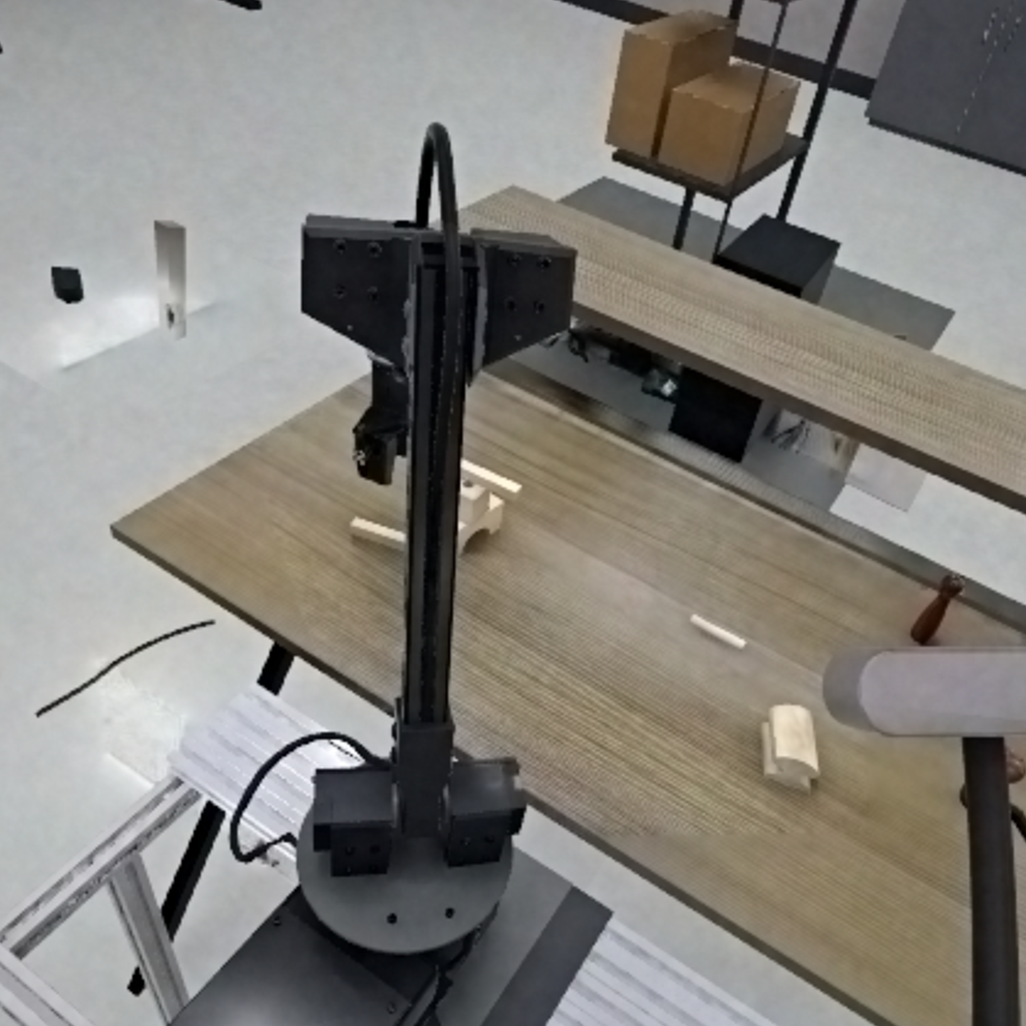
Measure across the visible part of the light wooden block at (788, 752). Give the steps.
Actual size ≈ 5.9 cm
Endpoints: (783, 705), (793, 788)
Size in pixels = √((793 - 783)² + (788 - 705)²) = 84 px
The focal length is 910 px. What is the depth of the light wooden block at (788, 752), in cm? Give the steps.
Distance = focal length × actual size / size in pixels = 910 × 5.9 / 84 = 63.9 cm
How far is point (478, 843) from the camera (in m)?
0.454
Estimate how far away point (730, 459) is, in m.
2.175
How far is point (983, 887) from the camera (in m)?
0.255
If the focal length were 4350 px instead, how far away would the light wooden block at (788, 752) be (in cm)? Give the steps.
Distance = focal length × actual size / size in pixels = 4350 × 5.9 / 84 = 305.5 cm
